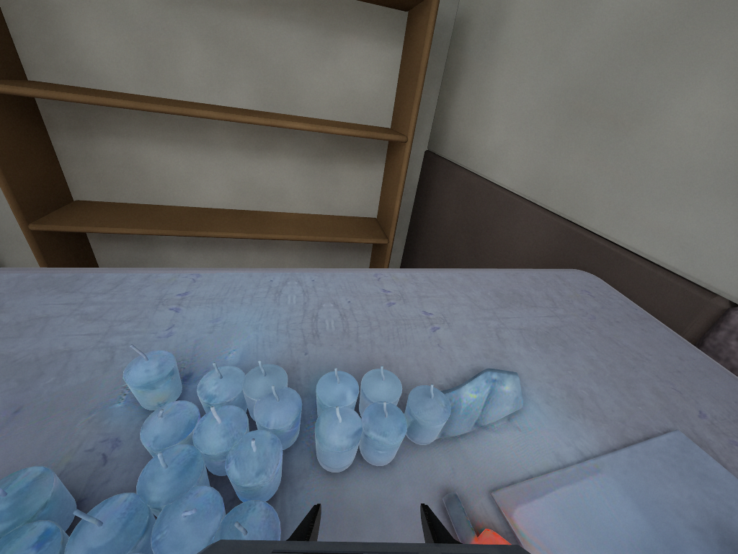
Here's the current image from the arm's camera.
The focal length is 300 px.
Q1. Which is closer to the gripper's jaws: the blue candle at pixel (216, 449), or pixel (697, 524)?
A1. Should be the blue candle at pixel (216, 449).

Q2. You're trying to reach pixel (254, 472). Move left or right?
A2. Left, judging by the image.

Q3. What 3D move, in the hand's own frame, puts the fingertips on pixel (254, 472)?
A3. Move 0.078 m to the left, 0.017 m down and 0.058 m forward.

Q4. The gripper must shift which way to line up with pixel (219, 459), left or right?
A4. That's left.

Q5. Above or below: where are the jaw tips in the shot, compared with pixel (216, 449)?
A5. The jaw tips appear below pixel (216, 449) in the shot.

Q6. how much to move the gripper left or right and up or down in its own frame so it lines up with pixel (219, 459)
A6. To line the gripper up with pixel (219, 459) in its own frame, it should move 0.108 m to the left and 0.016 m down.

